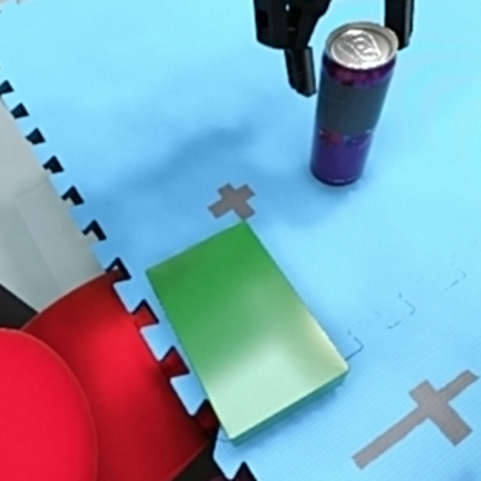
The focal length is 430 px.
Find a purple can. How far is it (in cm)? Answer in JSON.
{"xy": [341, 127], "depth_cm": 36.9}
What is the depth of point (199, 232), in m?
0.441
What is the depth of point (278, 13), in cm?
28.7
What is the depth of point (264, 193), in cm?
45.4
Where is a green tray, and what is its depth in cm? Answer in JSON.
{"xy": [218, 324], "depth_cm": 34.6}
